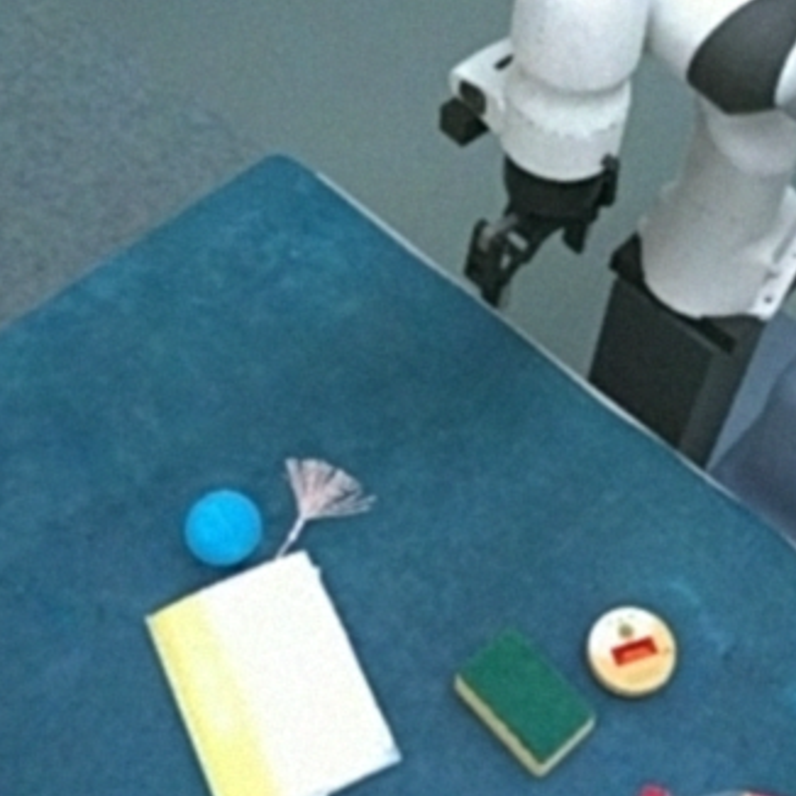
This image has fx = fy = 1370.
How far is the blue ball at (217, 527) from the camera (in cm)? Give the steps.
Real span ≈ 6.4 cm
Edges: (185, 527), (261, 527)
Span in pixels = 261 - 185 = 76 px
Depth = focal length × real span / span in pixels = 1370 × 6.4 / 76 = 115.4 cm
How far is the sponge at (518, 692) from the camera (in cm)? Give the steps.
Real span ≈ 11.1 cm
Edges: (481, 651), (570, 749)
Span in pixels = √((570 - 481)² + (749 - 651)²) = 132 px
Depth = focal length × real span / span in pixels = 1370 × 11.1 / 132 = 115.2 cm
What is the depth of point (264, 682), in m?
1.16
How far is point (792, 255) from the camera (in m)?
1.54
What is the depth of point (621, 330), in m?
1.56
